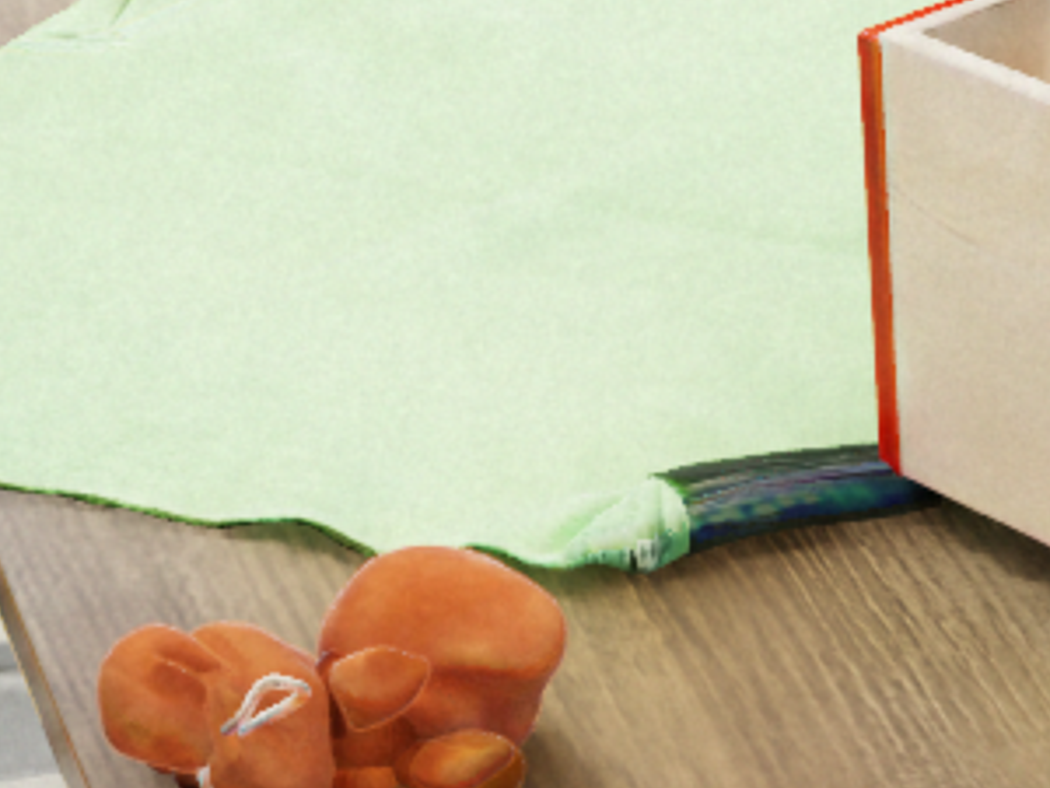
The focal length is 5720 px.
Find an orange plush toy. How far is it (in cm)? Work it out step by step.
Position in the image: (425, 712)
Endpoints: (175, 781), (563, 662)
Span in the image = √((563 - 175)² + (781 - 662)²) = 406 px
Actual span ≈ 7.2 cm
Distance = focal length × actual span / span in the image = 5720 × 7.2 / 406 = 101.4 cm
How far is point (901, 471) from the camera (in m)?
1.05
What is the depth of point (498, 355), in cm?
111.9
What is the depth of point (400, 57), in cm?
125.8
